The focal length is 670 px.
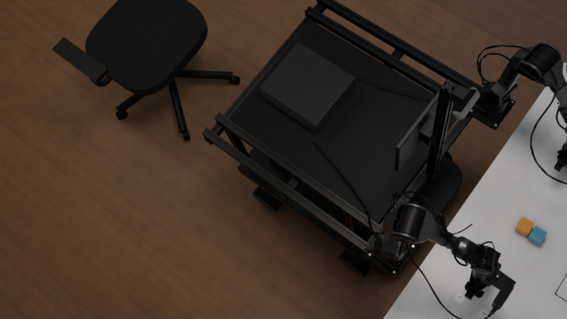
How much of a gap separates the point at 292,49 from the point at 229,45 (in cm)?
107.1

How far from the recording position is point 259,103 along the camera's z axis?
2.430 meters

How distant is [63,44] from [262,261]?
1.260 metres

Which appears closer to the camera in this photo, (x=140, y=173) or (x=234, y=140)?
(x=234, y=140)

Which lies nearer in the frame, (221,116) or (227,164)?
(221,116)

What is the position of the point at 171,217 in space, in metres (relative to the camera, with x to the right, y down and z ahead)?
(-0.527, 0.275, 3.131)

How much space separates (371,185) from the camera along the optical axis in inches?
89.04

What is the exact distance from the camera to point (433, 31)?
3.279 metres

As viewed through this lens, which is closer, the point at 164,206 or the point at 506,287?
the point at 506,287

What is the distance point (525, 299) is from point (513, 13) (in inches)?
66.69

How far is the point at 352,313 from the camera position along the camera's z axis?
9.384ft

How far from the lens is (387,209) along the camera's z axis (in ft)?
7.296

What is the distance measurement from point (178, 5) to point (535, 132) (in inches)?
63.66

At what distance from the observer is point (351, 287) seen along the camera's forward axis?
289.8 centimetres

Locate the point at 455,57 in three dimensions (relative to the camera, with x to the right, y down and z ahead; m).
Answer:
(0.830, -0.493, 3.214)

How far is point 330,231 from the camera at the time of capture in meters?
2.743

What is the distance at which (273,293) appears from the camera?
293.9 cm
